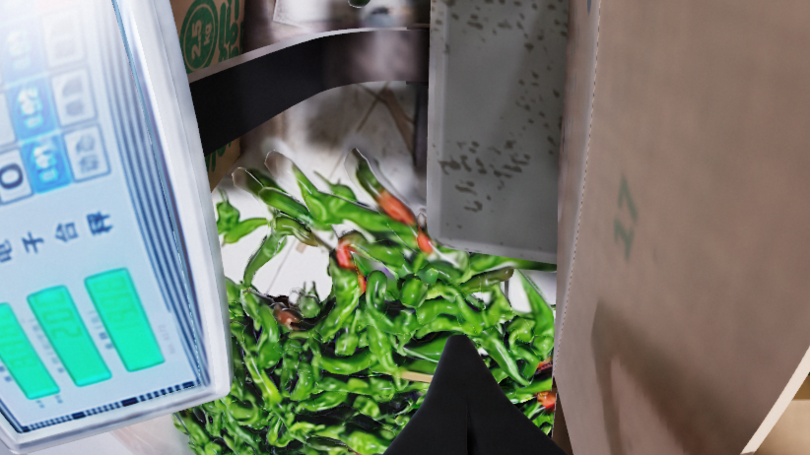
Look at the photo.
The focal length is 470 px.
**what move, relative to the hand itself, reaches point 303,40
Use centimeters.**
left: 10 centimetres, then up: 5 centimetres, then forward: 26 centimetres

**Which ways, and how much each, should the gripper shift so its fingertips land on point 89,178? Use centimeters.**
left: 13 centimetres, then up: 3 centimetres, then forward: 5 centimetres

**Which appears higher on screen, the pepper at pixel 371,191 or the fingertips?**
the pepper at pixel 371,191

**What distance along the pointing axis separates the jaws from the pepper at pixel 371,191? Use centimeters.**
35 centimetres

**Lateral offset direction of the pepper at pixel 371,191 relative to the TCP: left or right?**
left

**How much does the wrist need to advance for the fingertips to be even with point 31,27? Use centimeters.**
4 centimetres

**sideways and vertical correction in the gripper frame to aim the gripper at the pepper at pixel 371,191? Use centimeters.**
left: 7 centimetres, then down: 12 centimetres

